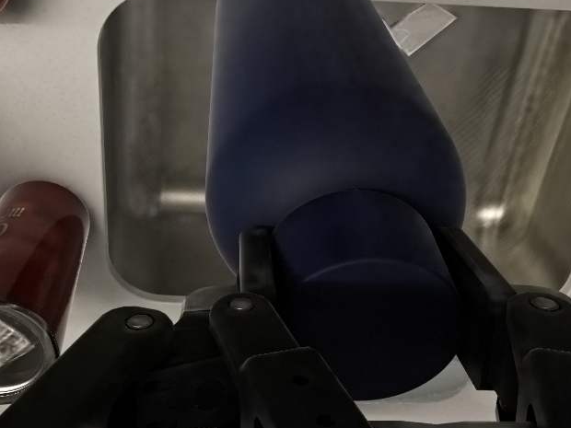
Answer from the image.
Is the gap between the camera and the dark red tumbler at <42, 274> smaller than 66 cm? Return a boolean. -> true
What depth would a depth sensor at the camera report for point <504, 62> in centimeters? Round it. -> 63 cm
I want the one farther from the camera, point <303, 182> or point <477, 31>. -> point <477, 31>
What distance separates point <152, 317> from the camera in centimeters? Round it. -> 12 cm
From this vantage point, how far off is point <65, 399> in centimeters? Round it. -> 10 cm
